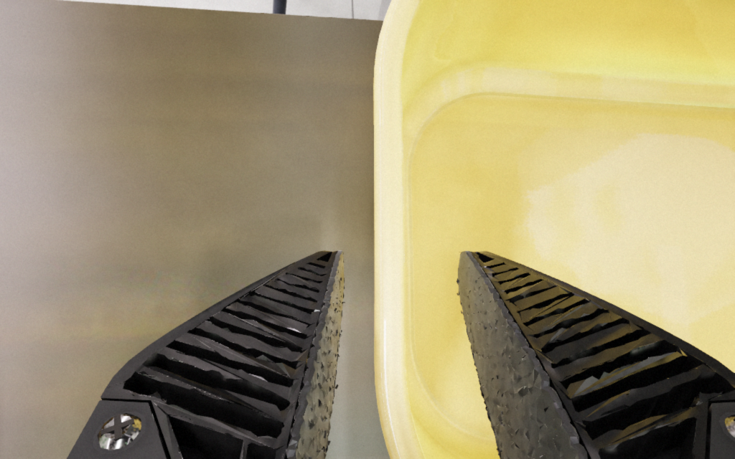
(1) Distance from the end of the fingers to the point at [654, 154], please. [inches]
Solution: 5.2 in.
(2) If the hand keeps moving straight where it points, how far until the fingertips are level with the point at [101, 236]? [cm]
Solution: 4.1 cm or so.
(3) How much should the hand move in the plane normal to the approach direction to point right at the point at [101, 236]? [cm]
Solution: The gripper should go 9.6 cm to the left and 1.8 cm down.
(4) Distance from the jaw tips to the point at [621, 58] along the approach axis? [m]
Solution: The point at [621, 58]: 0.089 m.
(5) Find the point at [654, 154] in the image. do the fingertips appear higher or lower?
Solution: The fingertips are lower in the image.
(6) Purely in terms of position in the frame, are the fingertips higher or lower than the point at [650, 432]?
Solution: In the frame, the fingertips appear higher than the point at [650, 432].
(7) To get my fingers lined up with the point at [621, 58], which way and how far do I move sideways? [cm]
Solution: About 8.5 cm to the right.
